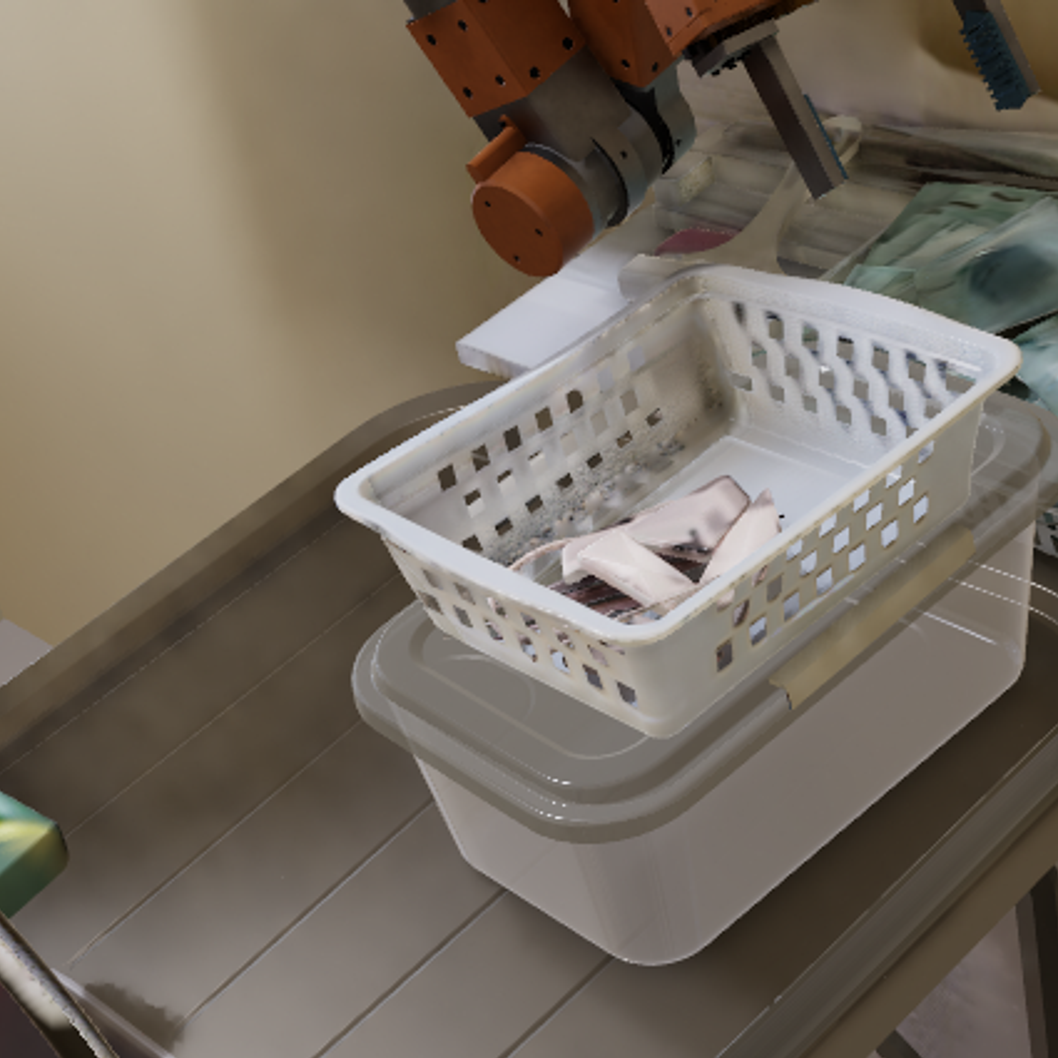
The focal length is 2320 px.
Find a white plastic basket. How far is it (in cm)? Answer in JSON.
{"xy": [884, 494], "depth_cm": 98.3}
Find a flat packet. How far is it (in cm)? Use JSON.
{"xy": [1041, 237], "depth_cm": 122.9}
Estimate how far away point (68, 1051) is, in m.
0.807
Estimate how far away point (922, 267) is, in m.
1.269
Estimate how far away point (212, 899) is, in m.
1.181
